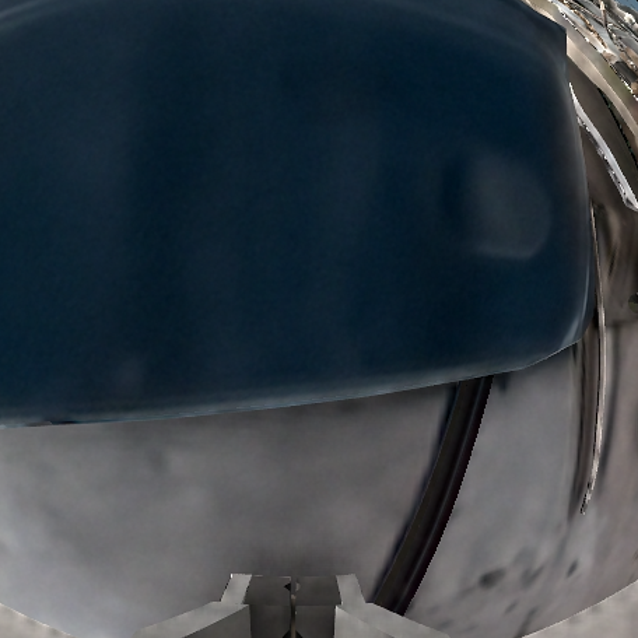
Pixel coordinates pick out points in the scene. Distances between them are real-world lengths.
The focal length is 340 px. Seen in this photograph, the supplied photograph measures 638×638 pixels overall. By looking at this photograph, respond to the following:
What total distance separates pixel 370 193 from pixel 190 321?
0.037 meters

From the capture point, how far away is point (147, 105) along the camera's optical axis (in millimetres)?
42

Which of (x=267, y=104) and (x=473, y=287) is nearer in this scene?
(x=267, y=104)

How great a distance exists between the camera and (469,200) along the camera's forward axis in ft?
0.213

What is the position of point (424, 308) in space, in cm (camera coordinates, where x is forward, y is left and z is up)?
(6.6, -2.1, 0.2)

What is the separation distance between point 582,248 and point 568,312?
21 millimetres

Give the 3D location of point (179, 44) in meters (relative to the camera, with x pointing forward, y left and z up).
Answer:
(0.042, 0.022, 0.048)

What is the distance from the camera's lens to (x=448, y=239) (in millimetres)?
65

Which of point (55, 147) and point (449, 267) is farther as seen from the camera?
point (449, 267)

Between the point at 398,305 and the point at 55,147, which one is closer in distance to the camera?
the point at 55,147

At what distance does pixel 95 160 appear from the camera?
41 millimetres

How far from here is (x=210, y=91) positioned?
1.80 inches

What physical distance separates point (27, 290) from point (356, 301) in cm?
5.7

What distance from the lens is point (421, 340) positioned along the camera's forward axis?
67 mm

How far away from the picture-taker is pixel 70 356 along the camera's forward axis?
0.045 meters

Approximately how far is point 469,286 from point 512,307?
0.017 m

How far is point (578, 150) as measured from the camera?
0.258ft
